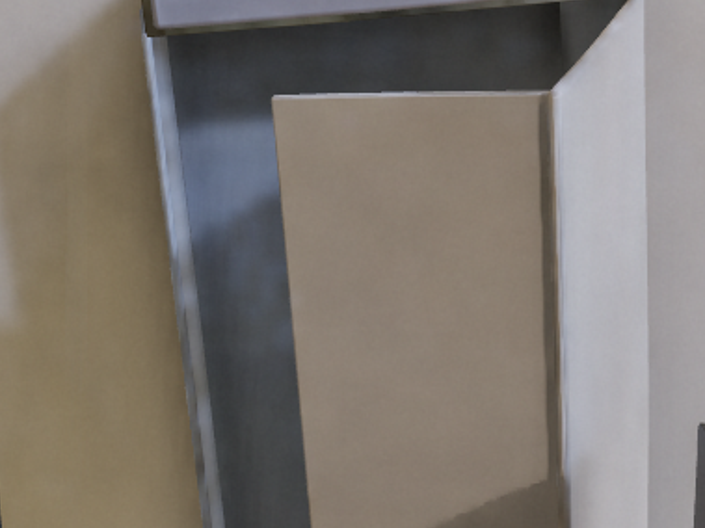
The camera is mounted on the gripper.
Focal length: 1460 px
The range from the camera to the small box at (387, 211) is seven inches.
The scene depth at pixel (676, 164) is eleven inches.
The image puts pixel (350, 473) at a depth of seven inches.
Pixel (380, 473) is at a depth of seven inches.
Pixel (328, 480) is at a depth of seven inches.
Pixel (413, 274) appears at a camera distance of seven inches.
